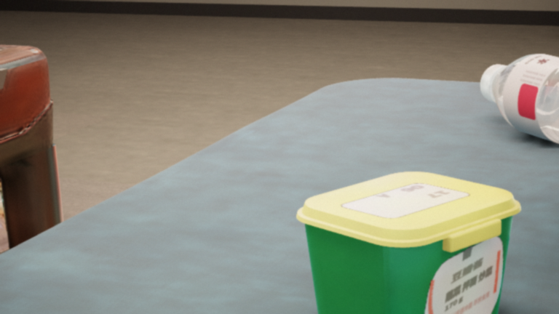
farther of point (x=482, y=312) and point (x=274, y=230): Point (x=274, y=230)
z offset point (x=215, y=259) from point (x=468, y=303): 13.8cm
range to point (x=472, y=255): 50.6cm
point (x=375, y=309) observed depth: 49.7cm
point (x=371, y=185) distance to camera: 54.8cm
